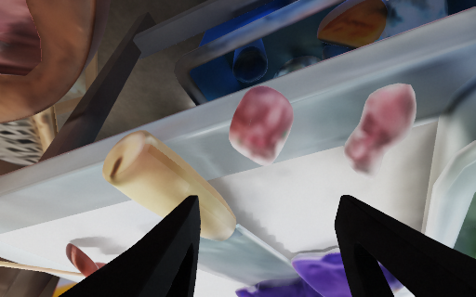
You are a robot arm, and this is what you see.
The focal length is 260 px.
Pointing the fingers straight at the meat skewer at (82,259) calls for a shift of 14.4 centimeters to the left and 13.2 centimeters down.
To center on the cleaver at (134,161), the arm must translate left.
Between the meat scrap at (271,115) and point (469,251), the end effector is closest to the meat scrap at (271,115).
Distance from the claw tips to point (53,14) is estimated at 26.7 centimeters.
